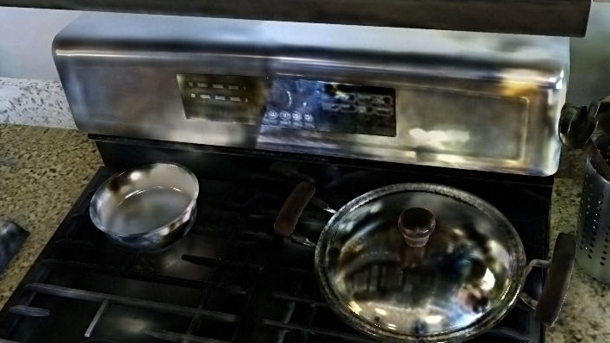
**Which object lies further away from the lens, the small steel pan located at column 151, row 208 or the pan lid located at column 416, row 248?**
the small steel pan

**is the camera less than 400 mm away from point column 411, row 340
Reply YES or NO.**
NO

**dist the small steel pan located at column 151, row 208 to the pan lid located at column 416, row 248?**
466 mm

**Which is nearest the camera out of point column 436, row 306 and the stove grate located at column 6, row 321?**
point column 436, row 306

